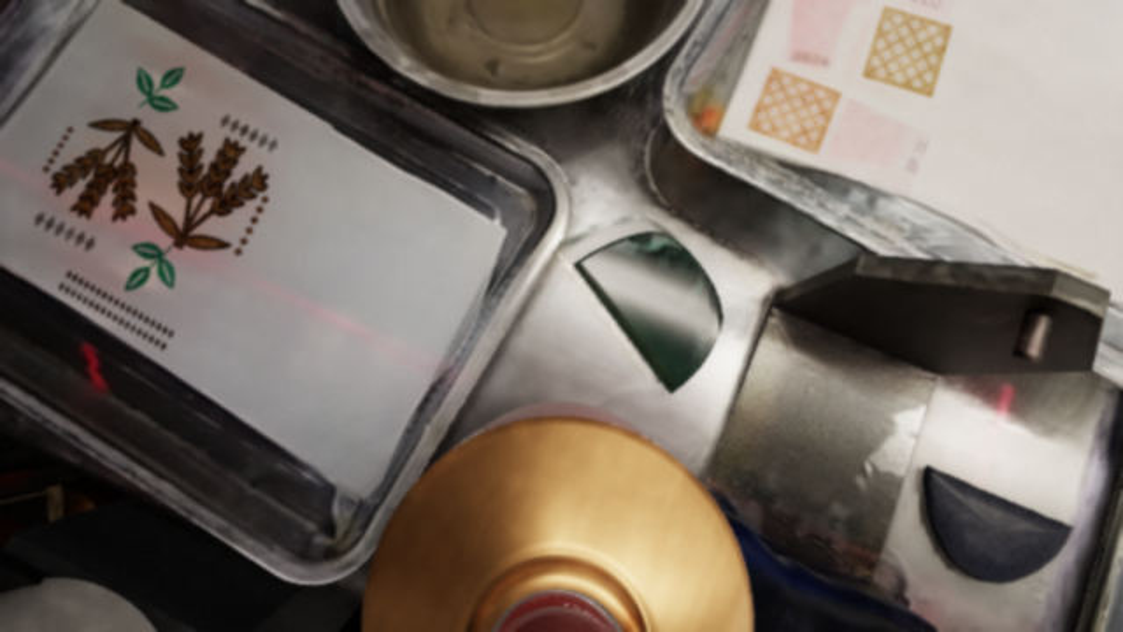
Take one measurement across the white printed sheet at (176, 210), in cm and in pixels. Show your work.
Real span: about 29.8 cm
Edge pixels: (10, 112), (438, 365)
Span in pixels = sqrt((438 - 10)^2 + (365 - 112)^2) = 497 px
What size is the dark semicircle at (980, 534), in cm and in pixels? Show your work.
Real span: about 6.6 cm
Edge pixels: (926, 512), (1048, 563)
Span in pixels = sqrt((1048 - 926)^2 + (563 - 512)^2) = 132 px
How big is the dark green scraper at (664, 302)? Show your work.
Real span: about 8.4 cm
Edge pixels: (617, 239), (707, 358)
Span in pixels = sqrt((707 - 617)^2 + (358 - 239)^2) = 149 px
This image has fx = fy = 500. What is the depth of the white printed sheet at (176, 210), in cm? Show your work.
Distance from the camera = focal length * real span / span in pixels = 500 * 29.8 / 497 = 30.0 cm
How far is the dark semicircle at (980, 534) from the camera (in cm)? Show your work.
Distance from the camera = focal length * real span / span in pixels = 500 * 6.6 / 132 = 25.0 cm
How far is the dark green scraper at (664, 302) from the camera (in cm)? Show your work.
Distance from the camera = focal length * real span / span in pixels = 500 * 8.4 / 149 = 28.2 cm
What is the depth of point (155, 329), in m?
0.279
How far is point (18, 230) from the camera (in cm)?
28.6
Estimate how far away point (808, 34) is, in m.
0.262
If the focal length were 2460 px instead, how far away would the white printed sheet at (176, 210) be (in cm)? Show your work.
Distance from the camera = focal length * real span / span in pixels = 2460 * 29.8 / 497 = 147.5 cm
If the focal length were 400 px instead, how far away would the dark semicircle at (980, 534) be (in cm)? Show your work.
Distance from the camera = focal length * real span / span in pixels = 400 * 6.6 / 132 = 20.0 cm
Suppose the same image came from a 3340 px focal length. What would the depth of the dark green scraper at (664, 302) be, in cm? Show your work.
Distance from the camera = focal length * real span / span in pixels = 3340 * 8.4 / 149 = 188.3 cm
